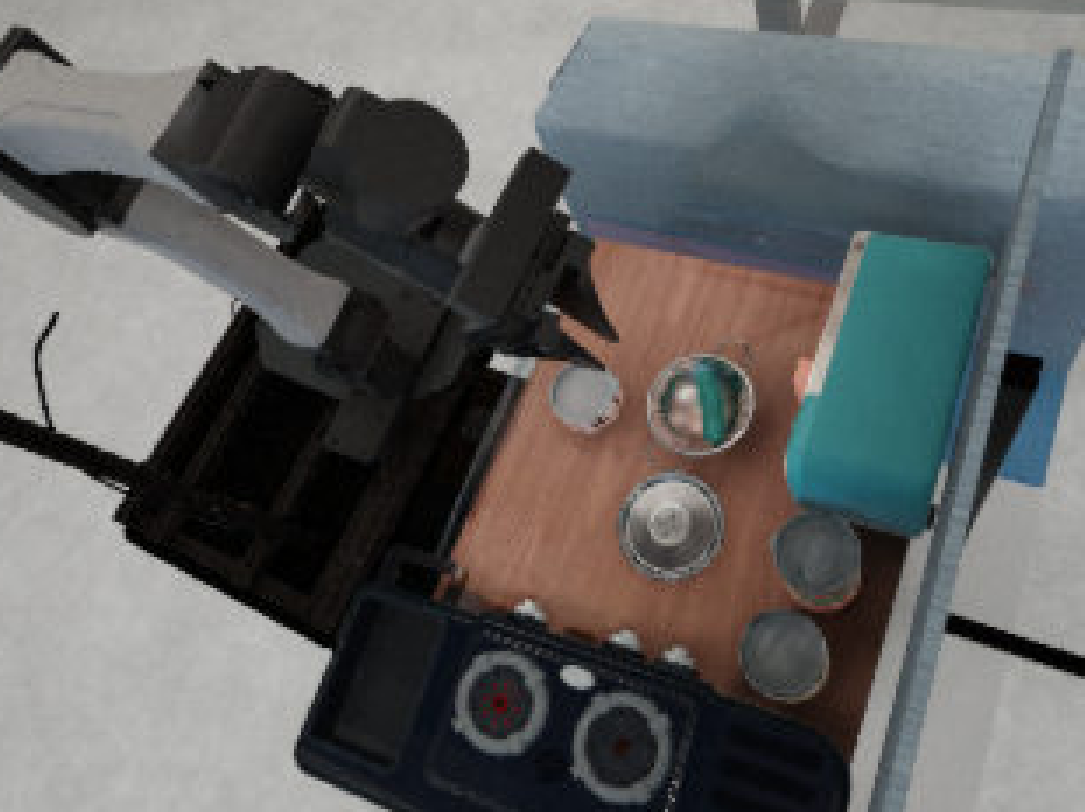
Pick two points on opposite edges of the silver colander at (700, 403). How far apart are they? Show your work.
Physical size ≈ 10.0 cm
Endpoints: (647, 419), (752, 389)
Apparent size = √((752 − 647)² + (419 − 389)²) = 109 px
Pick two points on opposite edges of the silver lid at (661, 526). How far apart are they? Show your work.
Physical size ≈ 9.9 cm
Endpoints: (616, 526), (723, 526)
Apparent size = 723 − 616 = 107 px
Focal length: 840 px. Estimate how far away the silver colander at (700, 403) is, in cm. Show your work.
Depth = focal length × physical size / apparent size = 840 × 10.0 / 109 = 77.1 cm
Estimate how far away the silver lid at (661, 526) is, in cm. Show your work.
Depth = focal length × physical size / apparent size = 840 × 9.9 / 107 = 77.7 cm
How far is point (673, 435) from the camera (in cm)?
78.0
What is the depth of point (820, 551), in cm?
64.9
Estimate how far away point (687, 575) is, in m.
0.740
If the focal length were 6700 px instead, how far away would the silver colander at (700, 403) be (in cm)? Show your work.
Depth = focal length × physical size / apparent size = 6700 × 10.0 / 109 = 614.7 cm
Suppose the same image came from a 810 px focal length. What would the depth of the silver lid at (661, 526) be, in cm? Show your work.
Depth = focal length × physical size / apparent size = 810 × 9.9 / 107 = 74.9 cm
